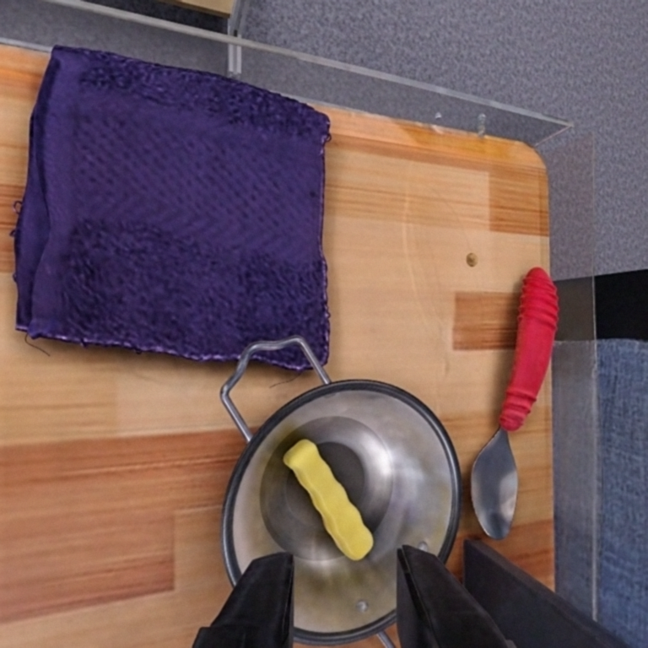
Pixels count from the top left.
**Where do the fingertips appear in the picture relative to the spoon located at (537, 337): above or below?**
Below.

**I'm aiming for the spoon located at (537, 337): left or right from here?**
Right.

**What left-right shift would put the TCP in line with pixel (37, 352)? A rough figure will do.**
Left 4 in.

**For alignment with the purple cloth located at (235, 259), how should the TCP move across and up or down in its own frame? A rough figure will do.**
Left 2 in, then up 4 in.

